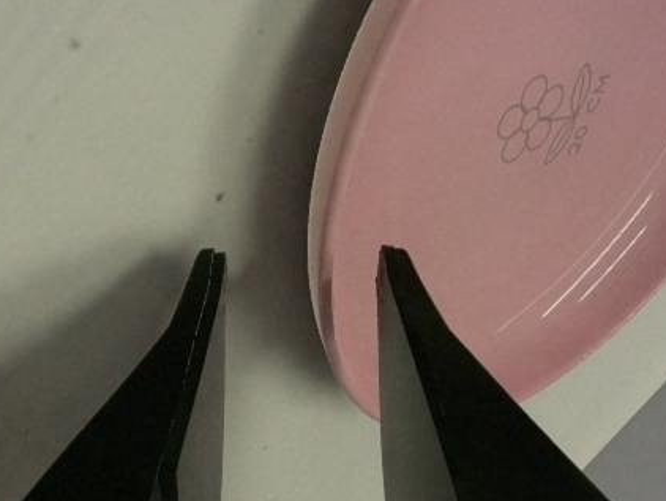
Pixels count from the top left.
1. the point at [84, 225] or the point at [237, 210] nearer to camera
point at [84, 225]
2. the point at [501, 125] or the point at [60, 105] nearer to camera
point at [60, 105]
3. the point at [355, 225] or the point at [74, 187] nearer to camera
point at [74, 187]
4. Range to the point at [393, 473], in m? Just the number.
0.117
